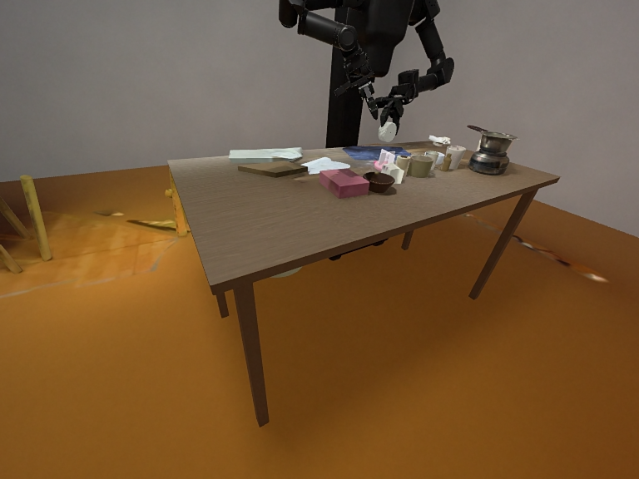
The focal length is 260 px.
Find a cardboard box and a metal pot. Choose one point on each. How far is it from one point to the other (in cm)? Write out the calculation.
Cardboard box: at (279, 169), depth: about 100.6 cm
Metal pot: at (493, 138), depth: about 108.9 cm
Gap in the image plane: about 90.0 cm
Depth gap = 108.9 - 100.6 = 8.3 cm
Total distance = sqrt(gap in the image plane^2 + depth gap^2) = sqrt(90.0^2 + 8.3^2) = 90.4 cm
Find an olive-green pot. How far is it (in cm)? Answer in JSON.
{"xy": [421, 169], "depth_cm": 104.9}
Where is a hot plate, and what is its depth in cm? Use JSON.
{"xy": [495, 168], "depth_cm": 112.4}
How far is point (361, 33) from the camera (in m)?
1.228
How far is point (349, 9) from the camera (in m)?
1.245
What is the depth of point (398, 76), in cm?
128.4
